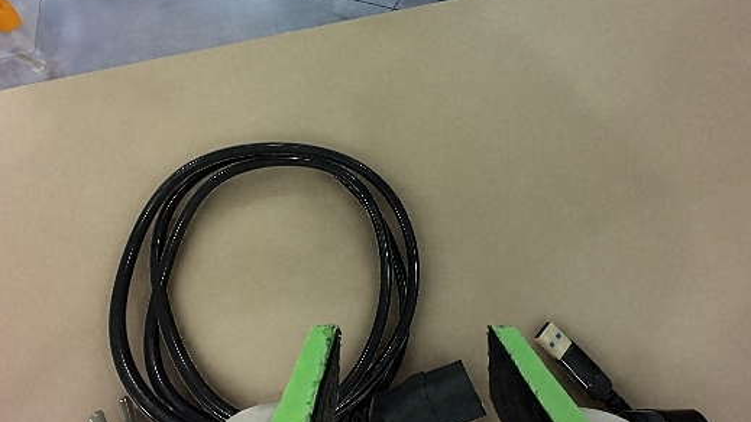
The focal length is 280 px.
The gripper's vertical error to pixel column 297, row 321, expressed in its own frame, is 2.4 cm down.
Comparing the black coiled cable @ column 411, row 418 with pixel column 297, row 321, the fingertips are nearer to the black coiled cable @ column 411, row 418.
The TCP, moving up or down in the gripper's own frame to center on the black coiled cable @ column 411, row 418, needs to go 5.0 cm down.
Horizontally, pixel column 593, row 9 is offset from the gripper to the right.
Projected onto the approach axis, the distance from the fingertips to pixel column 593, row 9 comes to 12.5 cm.
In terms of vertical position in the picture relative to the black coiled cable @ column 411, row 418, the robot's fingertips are further up.
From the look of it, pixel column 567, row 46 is 19.8 cm from the camera.
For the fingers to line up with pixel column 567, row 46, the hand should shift 12.1 cm to the right.
